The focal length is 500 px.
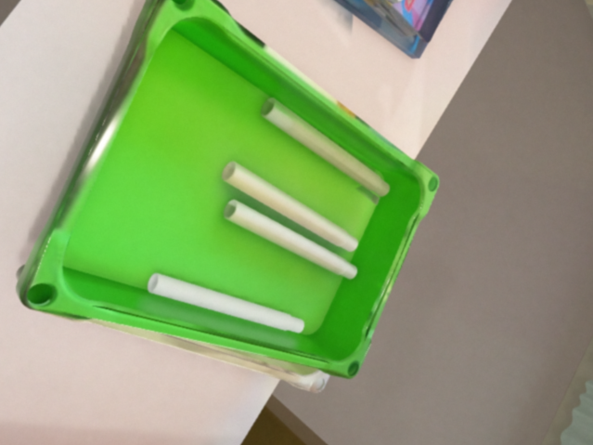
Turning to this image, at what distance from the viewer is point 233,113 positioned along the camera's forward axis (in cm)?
55.2

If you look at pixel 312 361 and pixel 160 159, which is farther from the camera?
pixel 312 361

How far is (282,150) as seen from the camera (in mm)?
604

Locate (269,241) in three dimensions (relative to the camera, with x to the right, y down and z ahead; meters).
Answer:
(-0.034, 0.023, 0.627)

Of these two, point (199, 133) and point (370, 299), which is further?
point (370, 299)

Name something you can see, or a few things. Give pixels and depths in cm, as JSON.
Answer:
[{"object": "white tubes", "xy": [236, 215], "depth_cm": 56.0}, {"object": "off-white tube", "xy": [268, 192], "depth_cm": 57.8}]

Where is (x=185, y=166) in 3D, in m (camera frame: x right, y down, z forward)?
(-0.120, -0.060, 0.534)

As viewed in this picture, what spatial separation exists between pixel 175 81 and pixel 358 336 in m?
0.401

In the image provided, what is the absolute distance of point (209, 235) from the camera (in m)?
0.573

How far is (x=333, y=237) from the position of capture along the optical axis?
660mm

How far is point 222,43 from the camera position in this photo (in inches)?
18.63

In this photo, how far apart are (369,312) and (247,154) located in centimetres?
27.4

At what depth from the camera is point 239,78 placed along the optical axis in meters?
0.546

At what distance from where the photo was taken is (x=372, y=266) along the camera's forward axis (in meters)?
0.698

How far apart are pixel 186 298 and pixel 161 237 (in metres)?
0.074

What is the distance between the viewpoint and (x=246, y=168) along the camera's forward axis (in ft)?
1.904

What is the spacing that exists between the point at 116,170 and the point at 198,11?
0.566 ft

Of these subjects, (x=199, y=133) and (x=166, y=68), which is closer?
(x=166, y=68)
